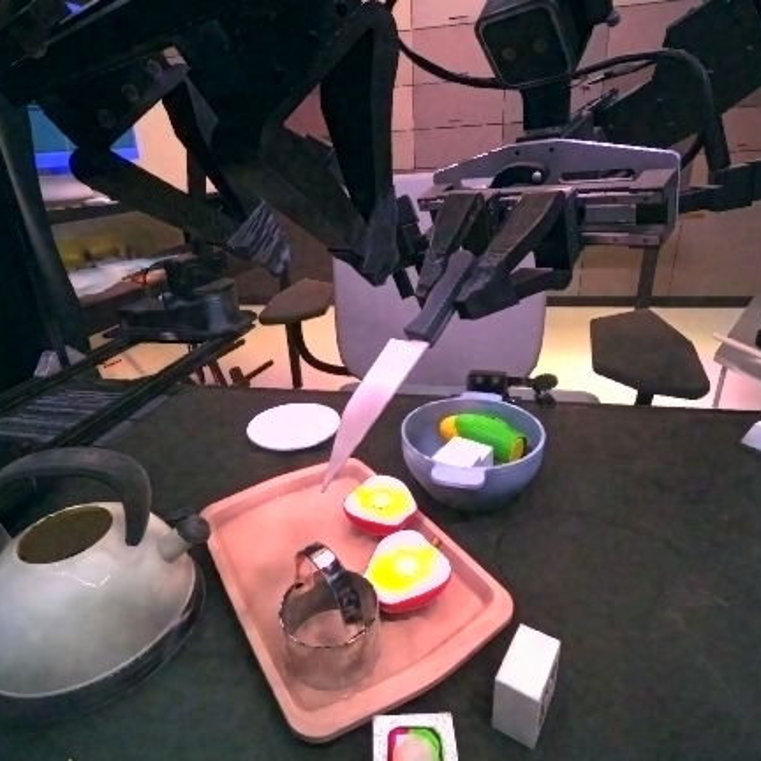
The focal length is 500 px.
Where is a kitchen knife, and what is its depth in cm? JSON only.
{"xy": [395, 374], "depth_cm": 23.6}
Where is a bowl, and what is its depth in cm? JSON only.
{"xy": [494, 483], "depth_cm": 37.2}
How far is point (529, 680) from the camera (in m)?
0.234
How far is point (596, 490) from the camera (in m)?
0.422
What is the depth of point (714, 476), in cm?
43.2
